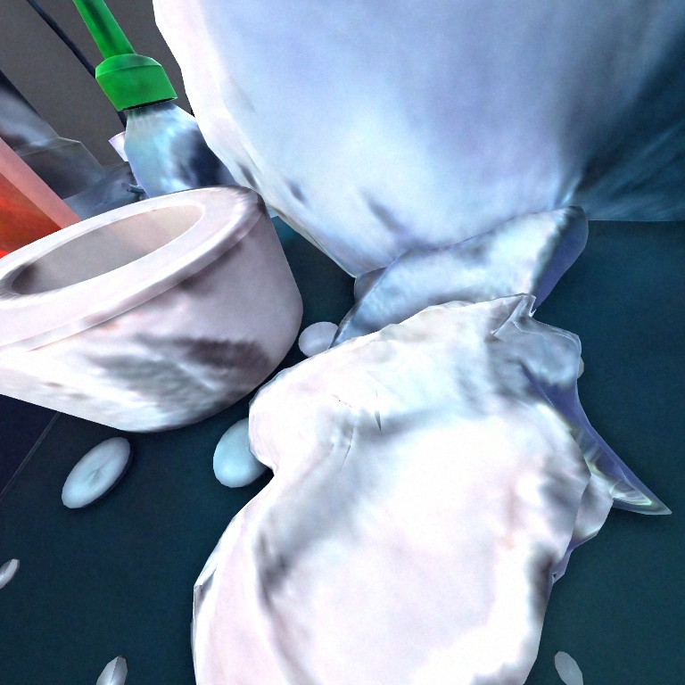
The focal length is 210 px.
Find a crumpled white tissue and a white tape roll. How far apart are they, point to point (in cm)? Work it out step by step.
Crumpled white tissue: pixel (405, 456), depth ≈ 5.1 cm
White tape roll: pixel (200, 267), depth ≈ 6.3 cm
Offset in the image plane ≈ 7.7 cm
Depth offset = 6.3 - 5.1 = 1.2 cm
Distance = √(offset in the image plane² + depth offset²) = √(7.7² + 1.2²) = 7.8 cm
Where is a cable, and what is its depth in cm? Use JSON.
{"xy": [89, 66], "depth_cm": 30.3}
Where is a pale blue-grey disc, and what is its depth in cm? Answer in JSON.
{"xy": [112, 465], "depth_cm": 8.8}
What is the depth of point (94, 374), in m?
0.061
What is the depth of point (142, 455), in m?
0.091
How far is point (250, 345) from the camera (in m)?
0.088
